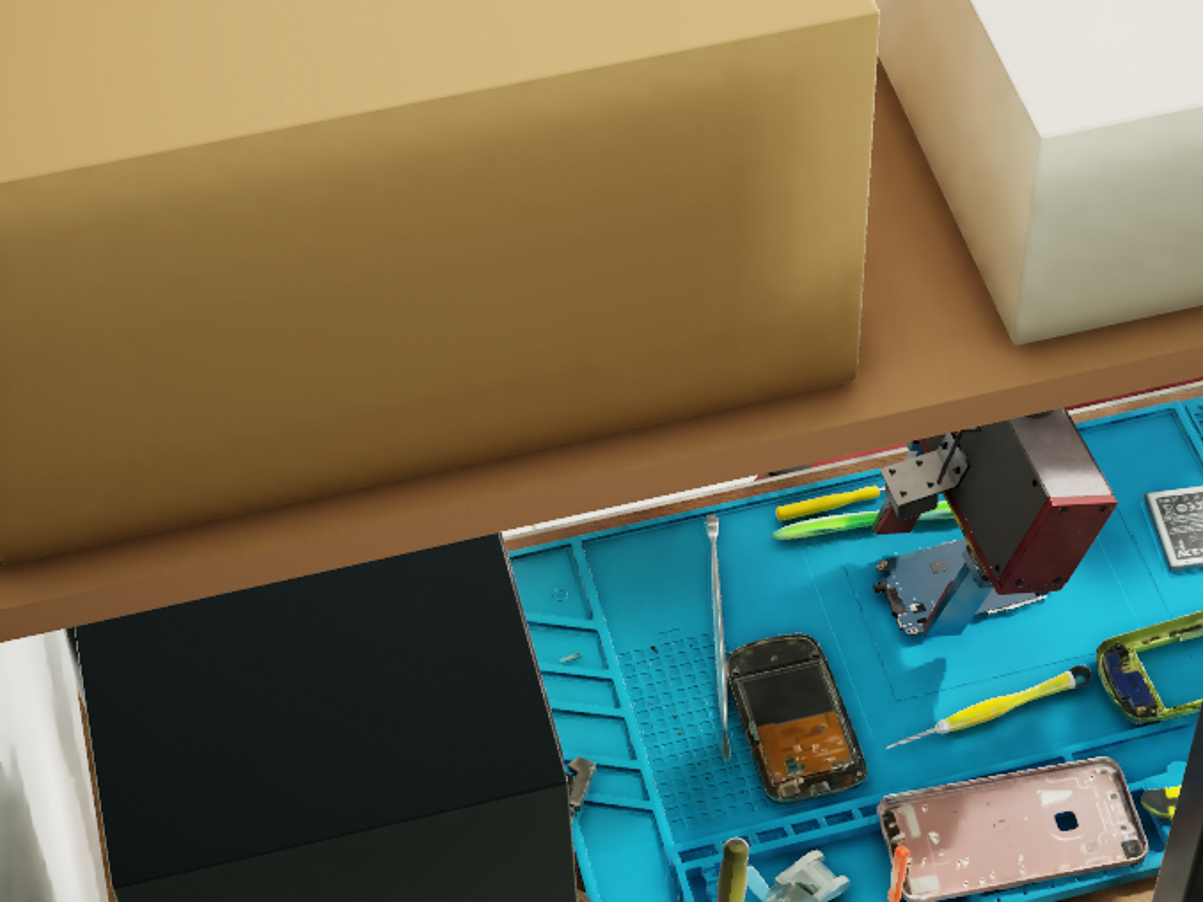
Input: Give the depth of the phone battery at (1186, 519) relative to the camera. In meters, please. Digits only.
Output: 1.59
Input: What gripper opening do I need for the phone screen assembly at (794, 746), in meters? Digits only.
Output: 0.06
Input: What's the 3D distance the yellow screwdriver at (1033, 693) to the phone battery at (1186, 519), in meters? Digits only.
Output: 0.16
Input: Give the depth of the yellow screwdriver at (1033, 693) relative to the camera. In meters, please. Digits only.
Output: 1.51
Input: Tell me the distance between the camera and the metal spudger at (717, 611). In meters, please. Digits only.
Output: 1.55
